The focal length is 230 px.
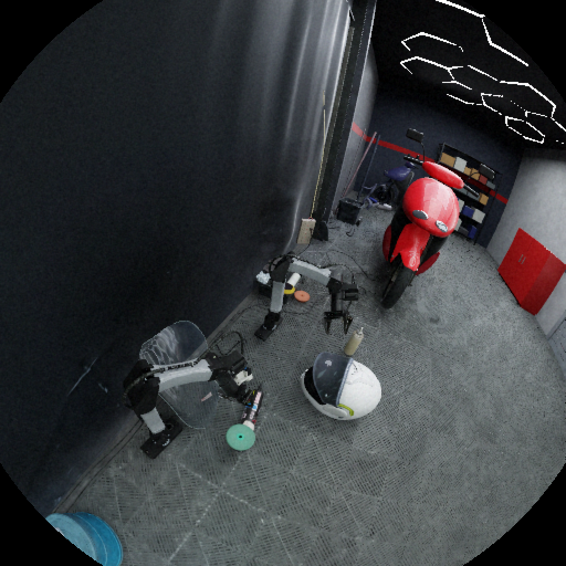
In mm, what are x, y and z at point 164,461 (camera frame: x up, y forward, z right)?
(-681, 612, -453)

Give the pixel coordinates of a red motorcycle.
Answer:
(408, 241)

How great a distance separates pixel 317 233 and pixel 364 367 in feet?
5.380

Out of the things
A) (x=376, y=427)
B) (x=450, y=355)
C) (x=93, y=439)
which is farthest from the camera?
(x=450, y=355)

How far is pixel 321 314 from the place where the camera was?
1.440 m

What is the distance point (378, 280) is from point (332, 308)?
1094 millimetres

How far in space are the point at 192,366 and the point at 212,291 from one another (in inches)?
20.40

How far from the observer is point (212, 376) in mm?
624

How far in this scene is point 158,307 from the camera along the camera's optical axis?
707mm

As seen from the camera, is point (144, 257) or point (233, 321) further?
point (233, 321)

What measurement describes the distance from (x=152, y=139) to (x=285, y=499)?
119.2 cm

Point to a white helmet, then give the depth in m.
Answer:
(334, 384), 0.813 m

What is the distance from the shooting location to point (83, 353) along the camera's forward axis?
410 mm

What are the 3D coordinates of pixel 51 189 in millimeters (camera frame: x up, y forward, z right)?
(175, 249, -433)

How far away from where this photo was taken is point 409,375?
1.125 metres

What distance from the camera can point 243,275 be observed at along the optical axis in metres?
1.320

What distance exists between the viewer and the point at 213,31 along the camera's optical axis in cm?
35.3

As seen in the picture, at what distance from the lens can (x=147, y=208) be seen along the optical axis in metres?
0.495

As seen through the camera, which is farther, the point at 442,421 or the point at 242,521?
the point at 442,421
